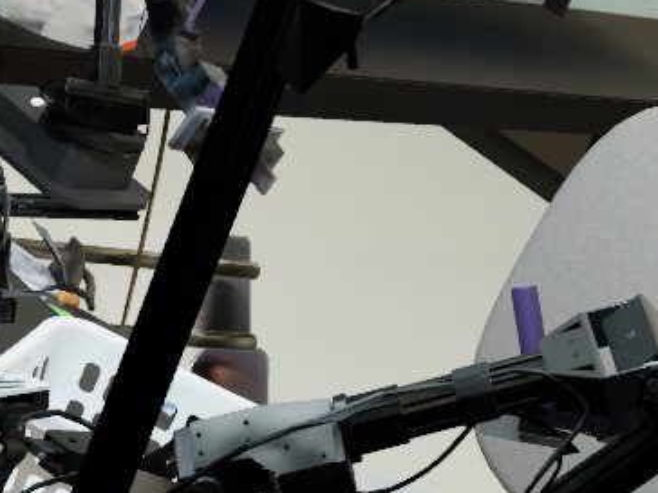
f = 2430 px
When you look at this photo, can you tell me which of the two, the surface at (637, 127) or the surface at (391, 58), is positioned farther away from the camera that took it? The surface at (391, 58)
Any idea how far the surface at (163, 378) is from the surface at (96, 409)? 3 feet
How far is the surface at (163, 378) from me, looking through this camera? 4 feet
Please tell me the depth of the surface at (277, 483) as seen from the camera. 5 feet
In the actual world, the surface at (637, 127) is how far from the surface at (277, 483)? 4 feet
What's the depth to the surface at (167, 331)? 4 feet
